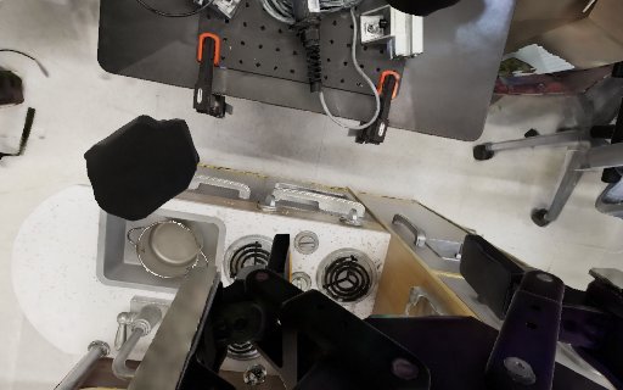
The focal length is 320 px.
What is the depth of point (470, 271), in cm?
14.9
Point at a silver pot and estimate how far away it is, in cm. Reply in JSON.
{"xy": [160, 254], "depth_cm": 73.5}
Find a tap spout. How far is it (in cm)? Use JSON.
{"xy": [134, 338], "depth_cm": 59.2}
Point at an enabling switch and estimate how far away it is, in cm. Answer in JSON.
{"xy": [310, 9], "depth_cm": 41.5}
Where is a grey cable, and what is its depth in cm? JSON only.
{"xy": [335, 3], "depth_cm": 43.3}
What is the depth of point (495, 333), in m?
0.089
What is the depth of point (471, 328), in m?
0.091
